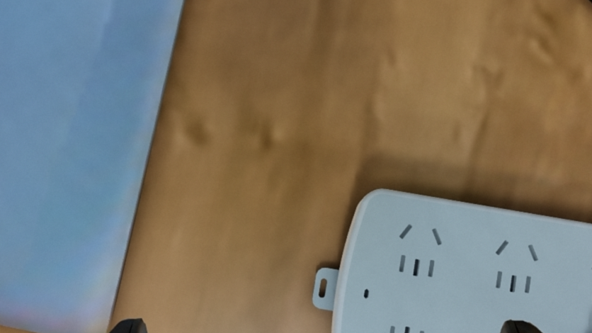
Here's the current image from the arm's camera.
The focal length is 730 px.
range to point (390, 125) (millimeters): 354
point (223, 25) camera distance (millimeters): 357
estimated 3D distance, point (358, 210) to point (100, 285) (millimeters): 123
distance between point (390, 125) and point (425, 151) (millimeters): 21
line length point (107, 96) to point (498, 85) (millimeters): 189
